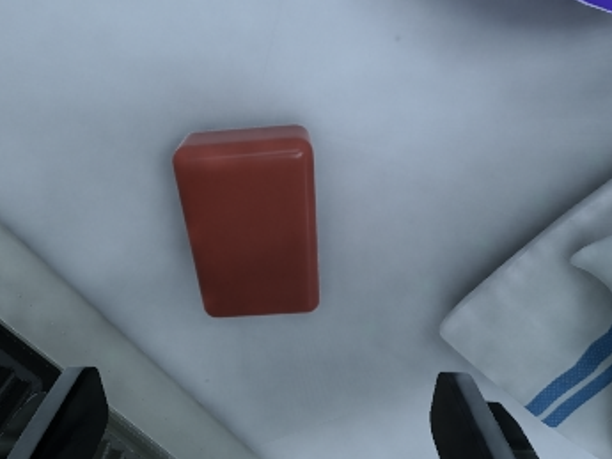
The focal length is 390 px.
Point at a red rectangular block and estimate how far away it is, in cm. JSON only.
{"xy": [243, 202], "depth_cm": 18.0}
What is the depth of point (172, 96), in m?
0.20
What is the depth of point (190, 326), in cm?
26.2
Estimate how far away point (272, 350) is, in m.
0.27
